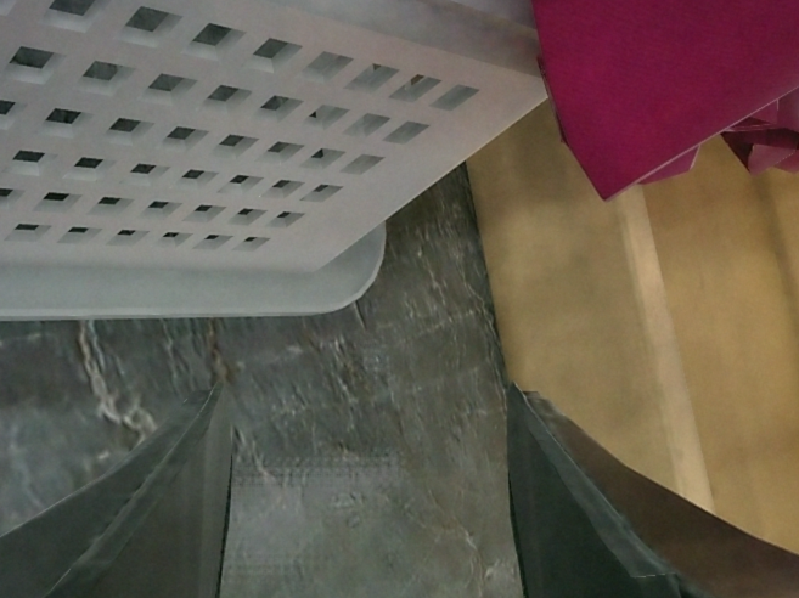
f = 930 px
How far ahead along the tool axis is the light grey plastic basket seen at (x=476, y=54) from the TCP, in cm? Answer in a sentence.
The forward offset of the light grey plastic basket seen at (x=476, y=54) from the gripper's fingertips along the gripper's pointing direction is 5.5 cm.
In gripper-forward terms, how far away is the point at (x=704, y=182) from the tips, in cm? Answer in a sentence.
The gripper's remaining advance to be level with the point at (x=704, y=182) is 22.9 cm.
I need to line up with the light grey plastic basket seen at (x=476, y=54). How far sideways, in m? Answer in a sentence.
Taken left-right from the claw, the light grey plastic basket seen at (x=476, y=54) is located 0.020 m to the right.
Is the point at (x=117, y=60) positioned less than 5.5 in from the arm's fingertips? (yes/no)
yes
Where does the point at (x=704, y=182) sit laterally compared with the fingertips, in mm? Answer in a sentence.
The left/right displacement of the point at (x=704, y=182) relative to the tool tip is 146 mm to the right.
